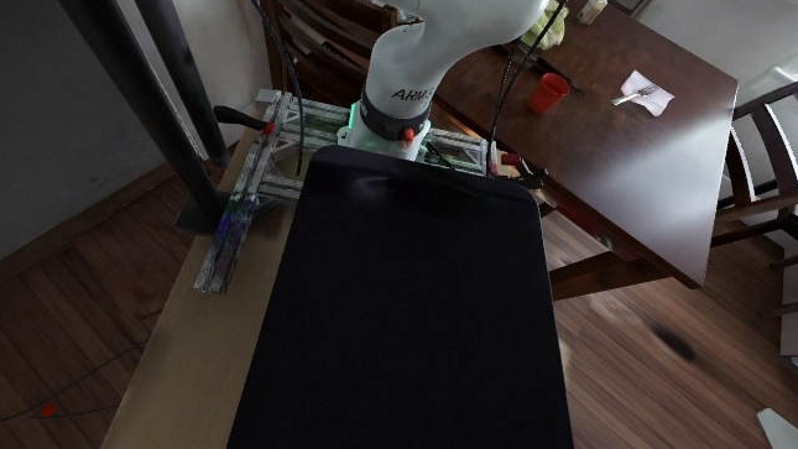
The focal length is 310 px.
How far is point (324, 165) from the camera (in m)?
0.36
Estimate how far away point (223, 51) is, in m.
1.13
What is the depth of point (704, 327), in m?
1.51
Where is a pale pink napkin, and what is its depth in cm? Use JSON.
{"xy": [656, 105], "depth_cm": 97.6}
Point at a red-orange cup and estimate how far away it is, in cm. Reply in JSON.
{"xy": [542, 95], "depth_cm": 80.2}
